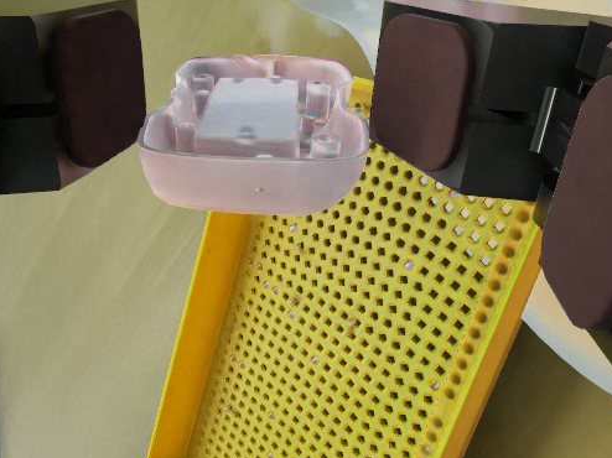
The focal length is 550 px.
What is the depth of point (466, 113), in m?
0.10
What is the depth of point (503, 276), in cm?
20.8
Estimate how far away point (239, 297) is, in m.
0.30
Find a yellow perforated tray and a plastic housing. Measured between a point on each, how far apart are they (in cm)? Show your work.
Yellow perforated tray: pixel (222, 308), depth ≈ 30.7 cm
Plastic housing: pixel (218, 154), depth ≈ 13.7 cm
Difference in the image plane ≈ 6.2 cm
Depth difference = 30.7 − 13.7 = 17.0 cm
Total distance = √(difference in the image plane² + depth difference²) = √(6.2² + 17.0²) = 18.1 cm
